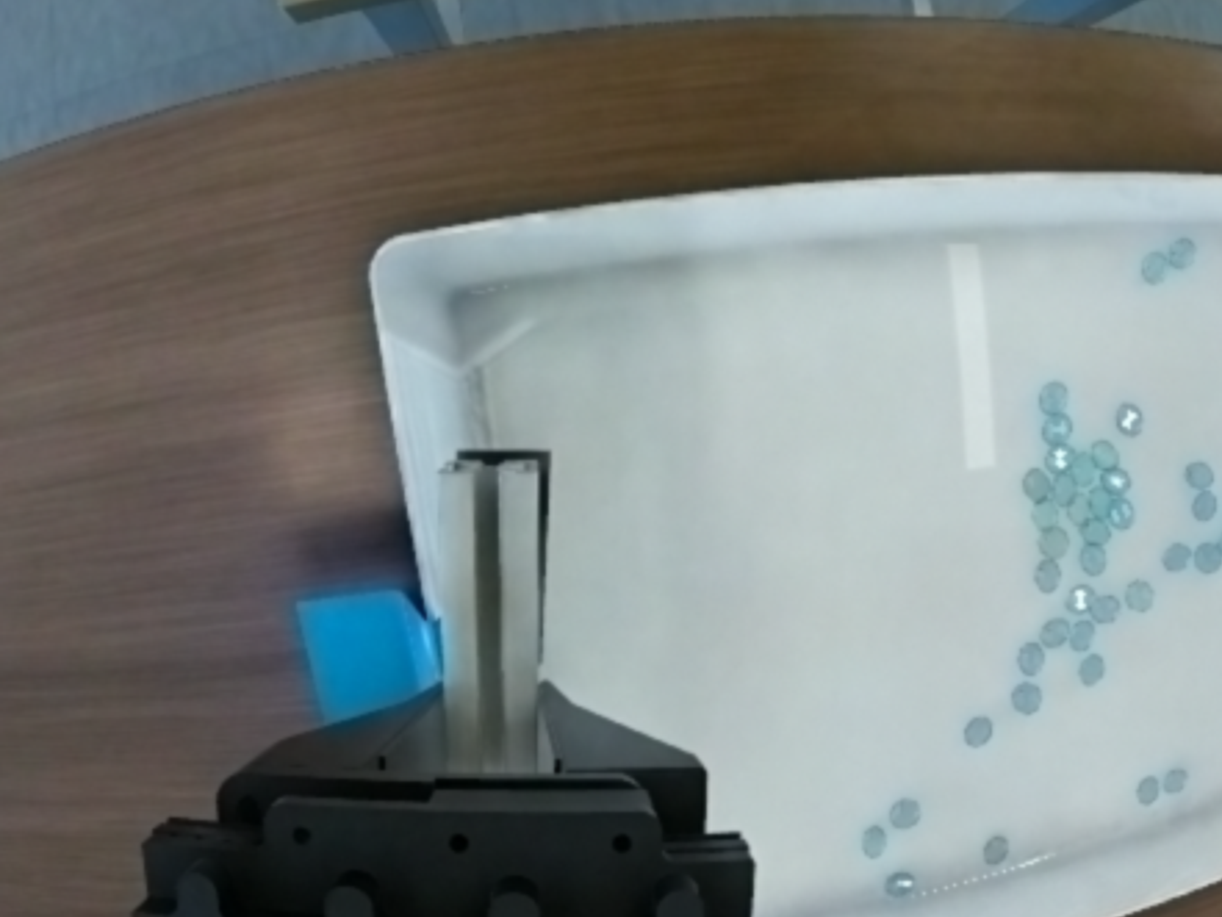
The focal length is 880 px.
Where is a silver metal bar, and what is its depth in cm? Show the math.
Position in the image: (475, 624)
Opposite edges: (441, 610), (542, 610)
Apparent size = 542 - 441 = 101 px
Real size ~ 2.0 cm
Distance from the camera = focal length * real size / apparent size = 880 * 2.0 / 101 = 17.4 cm
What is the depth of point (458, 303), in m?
0.241
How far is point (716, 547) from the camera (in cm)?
25.5
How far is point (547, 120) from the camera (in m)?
0.232
